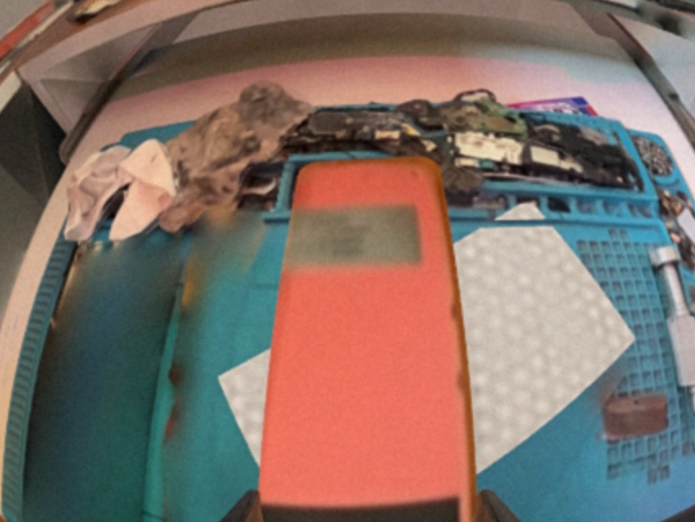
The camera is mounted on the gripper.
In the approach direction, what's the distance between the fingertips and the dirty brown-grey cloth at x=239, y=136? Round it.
0.15 meters.
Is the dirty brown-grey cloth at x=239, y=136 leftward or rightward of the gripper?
Left.
